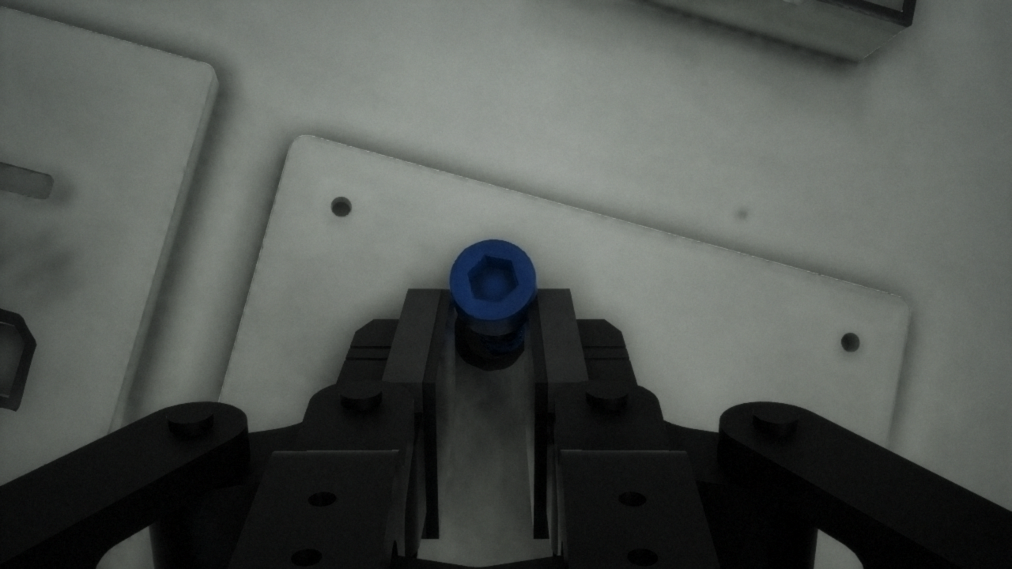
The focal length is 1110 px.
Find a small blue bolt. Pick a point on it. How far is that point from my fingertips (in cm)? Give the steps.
Where the fingertips would meet: pixel (489, 365), depth ≈ 16.6 cm
Small blue bolt: pixel (489, 291), depth ≈ 16.4 cm
Ahead = object depth − fingertip depth = 16.4 − 16.6 = -0.2 cm
Right of the fingertips ≈ 0.0 cm
Down from the fingertips ≈ -1.1 cm
Total distance = √(ahead² + right² + down²) = √((-0.2)² + 0.0² + (-1.1)²) = 1.1 cm
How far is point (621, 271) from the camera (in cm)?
18.7
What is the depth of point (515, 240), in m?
0.185
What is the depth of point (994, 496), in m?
0.202
